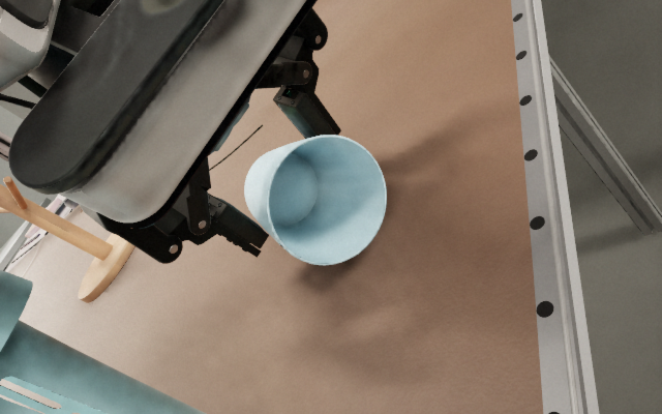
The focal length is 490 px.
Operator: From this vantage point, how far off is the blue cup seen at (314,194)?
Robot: Approx. 344 millimetres
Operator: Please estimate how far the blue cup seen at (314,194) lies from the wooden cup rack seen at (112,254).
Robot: Approx. 462 millimetres
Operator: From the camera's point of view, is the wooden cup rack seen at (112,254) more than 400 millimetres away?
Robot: Yes
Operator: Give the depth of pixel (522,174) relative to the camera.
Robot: Approx. 220 millimetres
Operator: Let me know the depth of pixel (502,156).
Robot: Approx. 237 millimetres
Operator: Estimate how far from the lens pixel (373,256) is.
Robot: Approx. 267 millimetres
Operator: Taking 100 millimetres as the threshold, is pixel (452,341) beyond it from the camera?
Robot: Yes
